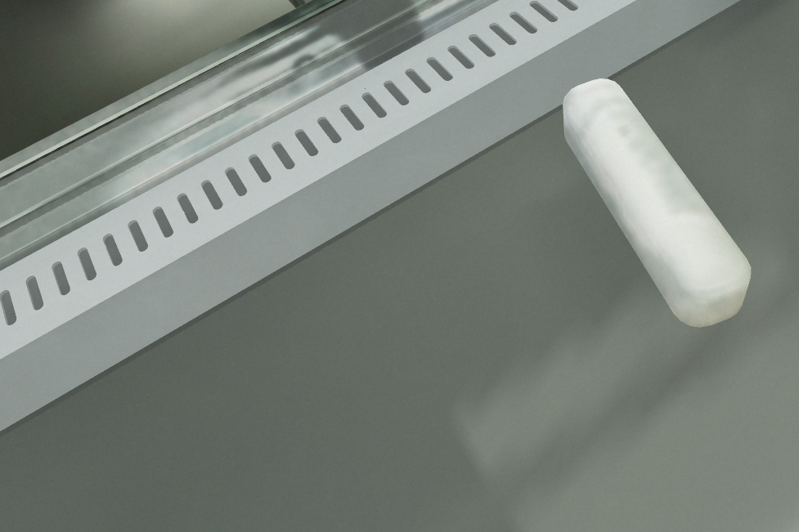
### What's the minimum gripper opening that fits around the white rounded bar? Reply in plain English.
roughly 2.7 cm

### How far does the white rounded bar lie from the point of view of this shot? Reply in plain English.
Depth: 22.9 cm.

